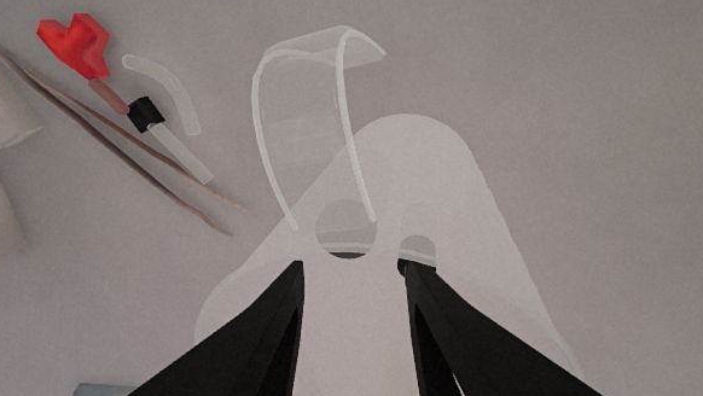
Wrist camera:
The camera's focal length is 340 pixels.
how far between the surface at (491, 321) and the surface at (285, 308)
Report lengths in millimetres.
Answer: 48 mm.
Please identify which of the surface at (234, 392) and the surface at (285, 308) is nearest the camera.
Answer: The surface at (234, 392).
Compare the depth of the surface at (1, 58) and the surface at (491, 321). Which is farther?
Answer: The surface at (1, 58).
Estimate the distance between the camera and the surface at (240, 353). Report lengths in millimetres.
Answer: 64 mm.
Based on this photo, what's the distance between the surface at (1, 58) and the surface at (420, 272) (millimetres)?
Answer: 272 mm.
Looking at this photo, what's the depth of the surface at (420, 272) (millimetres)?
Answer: 96 mm.
